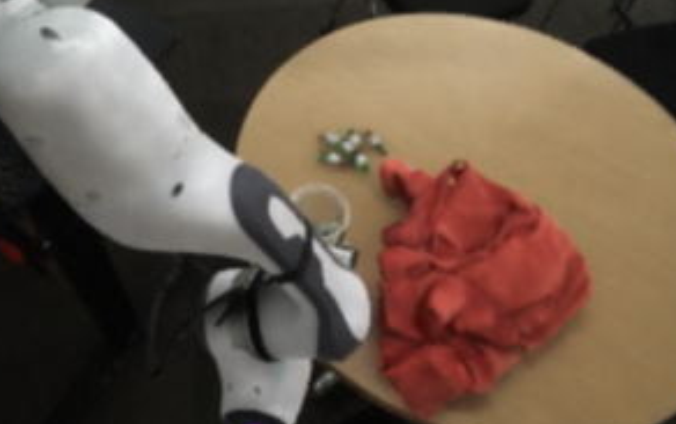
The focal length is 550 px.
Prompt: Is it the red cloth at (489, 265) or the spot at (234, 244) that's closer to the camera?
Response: spot at (234, 244)

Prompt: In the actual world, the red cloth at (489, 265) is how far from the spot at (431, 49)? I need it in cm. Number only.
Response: 56.6

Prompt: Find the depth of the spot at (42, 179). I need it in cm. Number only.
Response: 70.9

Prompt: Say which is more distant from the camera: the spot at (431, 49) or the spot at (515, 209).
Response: spot at (431, 49)

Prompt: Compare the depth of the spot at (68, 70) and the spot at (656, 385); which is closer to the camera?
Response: spot at (68, 70)

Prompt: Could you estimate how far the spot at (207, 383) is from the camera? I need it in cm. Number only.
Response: 148.2

